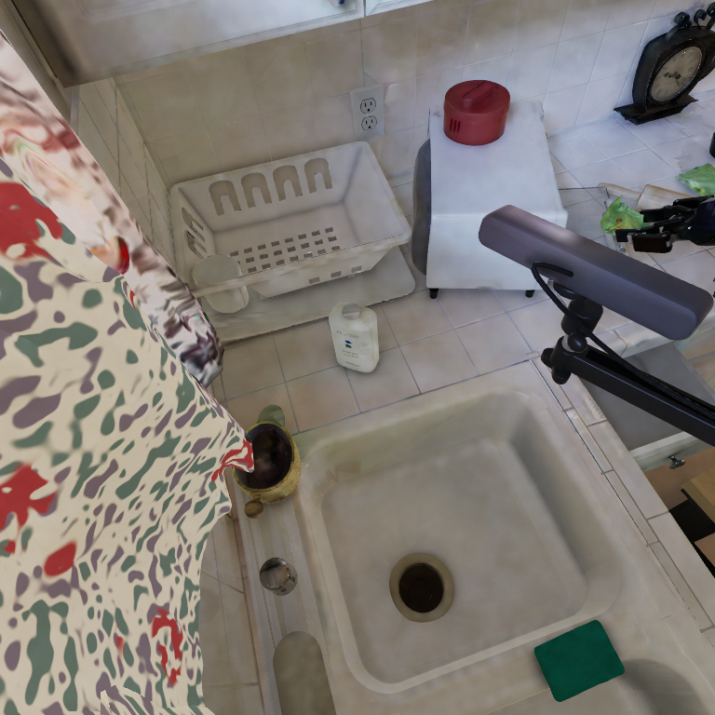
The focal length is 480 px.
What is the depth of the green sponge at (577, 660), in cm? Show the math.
Actual size ~ 10.0 cm
Edges: (543, 676), (611, 645)
Apparent size = sqrt((611 - 543)**2 + (676 - 645)**2) = 75 px
Distance from the camera = focal length * actual size / apparent size = 480 * 10.0 / 75 = 64.0 cm
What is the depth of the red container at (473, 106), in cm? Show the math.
Actual size ~ 11.4 cm
Edges: (444, 113), (508, 113)
Apparent size = 508 - 444 = 64 px
Distance from the camera = focal length * actual size / apparent size = 480 * 11.4 / 64 = 85.5 cm
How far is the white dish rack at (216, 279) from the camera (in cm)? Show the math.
Actual size ~ 43.8 cm
Edges: (176, 254), (398, 202)
Apparent size = sqrt((398 - 176)**2 + (254 - 202)**2) = 228 px
Distance from the camera = focal length * actual size / apparent size = 480 * 43.8 / 228 = 92.2 cm
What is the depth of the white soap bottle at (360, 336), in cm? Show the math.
Actual size ~ 7.8 cm
Edges: (332, 338), (377, 335)
Apparent size = sqrt((377 - 332)**2 + (338 - 335)**2) = 45 px
Distance from the camera = focal length * actual size / apparent size = 480 * 7.8 / 45 = 83.2 cm
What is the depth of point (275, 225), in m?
1.083
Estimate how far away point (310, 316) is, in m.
0.948
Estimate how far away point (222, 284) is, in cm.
84.9
